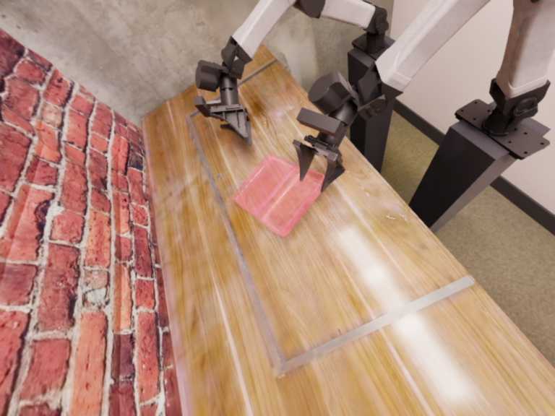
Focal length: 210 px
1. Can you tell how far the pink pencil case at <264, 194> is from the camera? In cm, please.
Measured from the camera, the pink pencil case at <264, 194> is 68.7 centimeters away.
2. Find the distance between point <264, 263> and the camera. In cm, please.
In this image, the depth of point <264, 263> is roughly 60.5 centimeters.
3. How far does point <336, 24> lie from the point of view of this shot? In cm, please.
The depth of point <336, 24> is 116.5 centimeters.
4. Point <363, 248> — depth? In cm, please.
The camera is separated from point <363, 248> by 53.8 centimeters.
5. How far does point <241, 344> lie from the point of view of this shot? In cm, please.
Relative to the camera, point <241, 344> sits at a depth of 54.0 centimeters.
